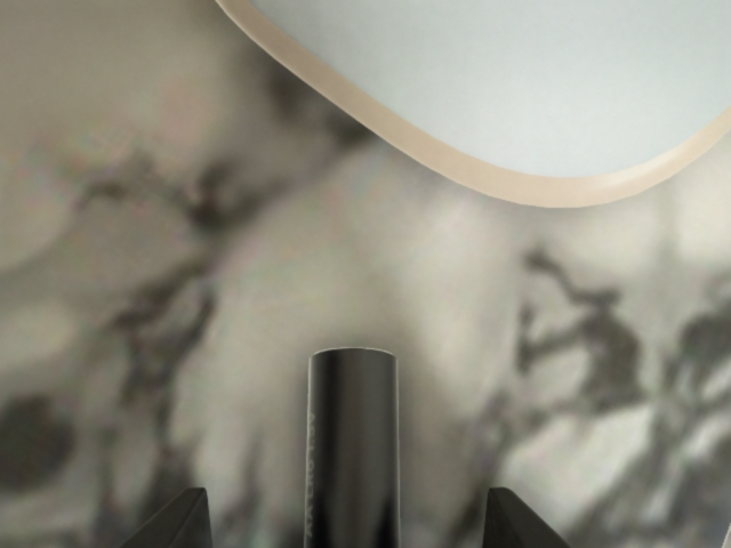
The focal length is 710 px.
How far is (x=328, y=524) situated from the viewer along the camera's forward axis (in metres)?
0.100

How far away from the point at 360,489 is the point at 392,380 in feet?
0.056

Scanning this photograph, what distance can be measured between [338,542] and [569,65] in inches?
2.99

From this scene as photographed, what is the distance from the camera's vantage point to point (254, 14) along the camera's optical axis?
0.388ft

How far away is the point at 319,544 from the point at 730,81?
8.6cm

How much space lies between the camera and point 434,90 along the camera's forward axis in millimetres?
110

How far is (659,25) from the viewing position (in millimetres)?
102

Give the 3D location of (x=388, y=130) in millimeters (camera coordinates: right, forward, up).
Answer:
(4, 113, 23)

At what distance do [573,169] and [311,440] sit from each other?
56 mm

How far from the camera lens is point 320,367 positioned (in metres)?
0.108

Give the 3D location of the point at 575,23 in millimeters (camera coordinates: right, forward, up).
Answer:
(31, 105, 37)

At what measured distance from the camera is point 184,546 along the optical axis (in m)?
0.091

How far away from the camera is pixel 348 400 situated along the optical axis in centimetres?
10.5

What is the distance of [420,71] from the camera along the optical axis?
11.1 centimetres
